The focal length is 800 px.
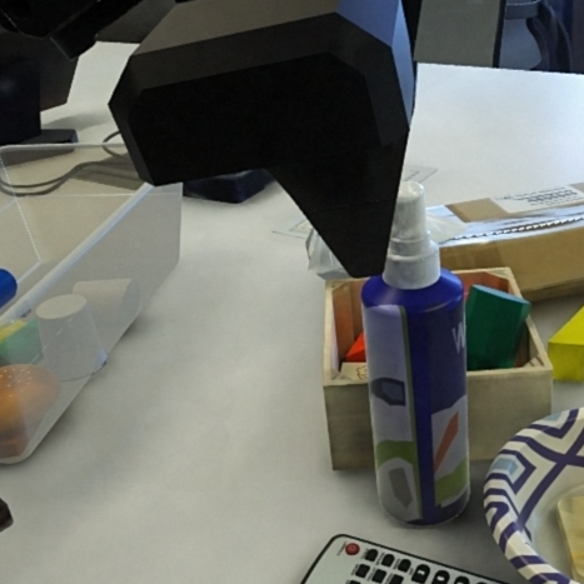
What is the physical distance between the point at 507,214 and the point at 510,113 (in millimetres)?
481

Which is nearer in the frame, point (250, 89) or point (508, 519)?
point (250, 89)

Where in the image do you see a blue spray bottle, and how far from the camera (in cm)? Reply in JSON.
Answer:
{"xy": [404, 369], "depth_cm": 39.0}

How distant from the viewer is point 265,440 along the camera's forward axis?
52.3 centimetres

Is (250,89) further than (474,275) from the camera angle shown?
No

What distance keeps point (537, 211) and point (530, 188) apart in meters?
0.20

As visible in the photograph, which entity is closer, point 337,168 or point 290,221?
point 337,168

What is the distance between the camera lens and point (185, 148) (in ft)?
0.55

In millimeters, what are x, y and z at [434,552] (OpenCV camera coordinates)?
(76, 136, 423)

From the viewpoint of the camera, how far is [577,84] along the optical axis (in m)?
1.18

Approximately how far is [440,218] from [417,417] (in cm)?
29.4

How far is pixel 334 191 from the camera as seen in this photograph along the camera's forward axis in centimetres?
22.7

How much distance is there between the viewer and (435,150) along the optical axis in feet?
3.22

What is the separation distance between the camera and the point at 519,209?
666 mm

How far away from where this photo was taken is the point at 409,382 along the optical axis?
393mm

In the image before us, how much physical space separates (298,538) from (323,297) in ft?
0.89

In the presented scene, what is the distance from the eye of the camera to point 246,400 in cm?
56.4

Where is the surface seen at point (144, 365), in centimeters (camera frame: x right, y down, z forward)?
(-11.0, 5.5, 62.1)
